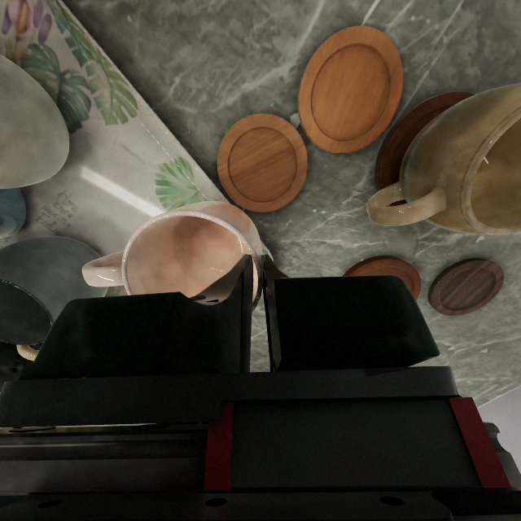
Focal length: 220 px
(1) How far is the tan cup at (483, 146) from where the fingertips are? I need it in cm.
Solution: 15.2 centimetres
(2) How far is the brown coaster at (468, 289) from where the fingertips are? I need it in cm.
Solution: 32.3 centimetres
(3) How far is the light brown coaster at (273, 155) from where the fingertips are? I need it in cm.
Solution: 12.2 centimetres
